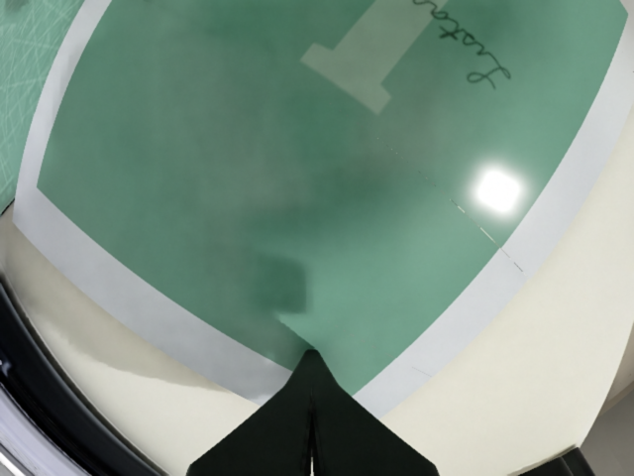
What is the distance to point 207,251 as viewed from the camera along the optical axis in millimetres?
94

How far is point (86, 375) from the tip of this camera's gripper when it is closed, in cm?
14.5

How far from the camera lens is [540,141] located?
79 millimetres

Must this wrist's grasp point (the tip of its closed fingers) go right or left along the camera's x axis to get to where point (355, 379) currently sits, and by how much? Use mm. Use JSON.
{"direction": "right", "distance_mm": 18}

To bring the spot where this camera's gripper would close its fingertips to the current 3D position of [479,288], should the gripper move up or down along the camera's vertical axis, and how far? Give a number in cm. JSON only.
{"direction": "up", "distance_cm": 3.0}

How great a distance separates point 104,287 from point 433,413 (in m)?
0.169

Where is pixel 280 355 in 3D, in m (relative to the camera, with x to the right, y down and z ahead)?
(-0.014, 0.046, 0.109)

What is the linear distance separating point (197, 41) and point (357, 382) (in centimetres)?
14.0

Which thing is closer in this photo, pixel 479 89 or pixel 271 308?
pixel 479 89

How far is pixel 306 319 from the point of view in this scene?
10.3cm

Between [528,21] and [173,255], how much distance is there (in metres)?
0.153

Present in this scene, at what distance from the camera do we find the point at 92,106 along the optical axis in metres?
0.076

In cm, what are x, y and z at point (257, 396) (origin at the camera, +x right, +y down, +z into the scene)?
(-2.7, 7.1, 11.8)

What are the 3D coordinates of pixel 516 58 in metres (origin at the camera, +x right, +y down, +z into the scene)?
(0.067, -0.061, 0.070)

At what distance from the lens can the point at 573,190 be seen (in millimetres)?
84

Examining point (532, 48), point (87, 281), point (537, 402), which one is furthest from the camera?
point (537, 402)

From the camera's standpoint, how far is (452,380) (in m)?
0.118

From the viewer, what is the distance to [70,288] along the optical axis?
0.107 m

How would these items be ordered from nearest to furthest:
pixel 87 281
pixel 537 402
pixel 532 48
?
pixel 532 48 < pixel 87 281 < pixel 537 402

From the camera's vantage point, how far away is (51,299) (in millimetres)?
110

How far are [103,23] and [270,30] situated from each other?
6.6 cm

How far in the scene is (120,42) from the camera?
2.72 inches

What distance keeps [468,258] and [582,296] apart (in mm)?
86

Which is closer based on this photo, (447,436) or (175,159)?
(175,159)

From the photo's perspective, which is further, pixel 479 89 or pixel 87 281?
pixel 87 281

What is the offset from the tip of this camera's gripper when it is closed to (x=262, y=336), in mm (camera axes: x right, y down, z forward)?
(-19, -12, -5)

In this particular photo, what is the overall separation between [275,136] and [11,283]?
0.188 meters
